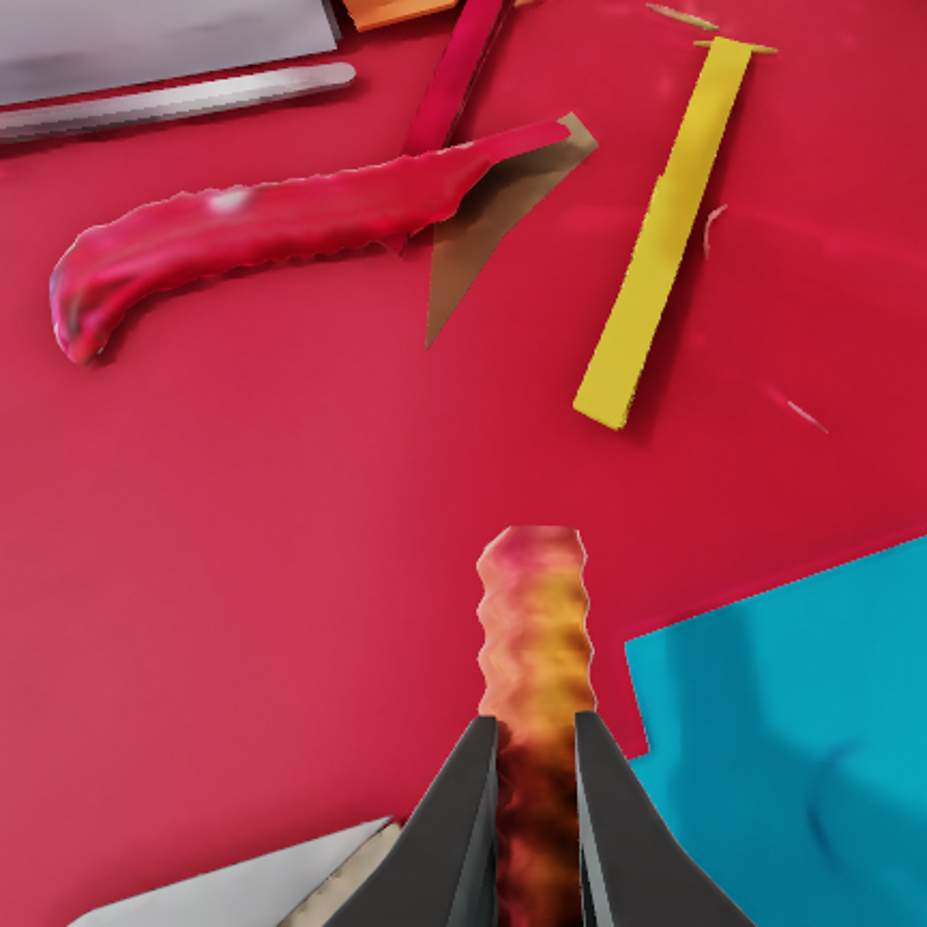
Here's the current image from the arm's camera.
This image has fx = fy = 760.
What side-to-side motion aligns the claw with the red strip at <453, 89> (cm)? 2.3 centimeters to the left
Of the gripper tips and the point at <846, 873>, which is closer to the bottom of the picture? The point at <846, 873>
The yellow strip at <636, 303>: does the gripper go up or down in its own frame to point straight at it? Up
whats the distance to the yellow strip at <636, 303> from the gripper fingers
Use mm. 119 millimeters
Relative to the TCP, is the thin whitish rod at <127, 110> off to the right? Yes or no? No
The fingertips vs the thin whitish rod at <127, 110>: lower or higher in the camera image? Lower
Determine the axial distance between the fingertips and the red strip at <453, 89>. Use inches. 6.6 inches
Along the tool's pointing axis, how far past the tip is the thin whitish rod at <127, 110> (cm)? 16.0 centimeters
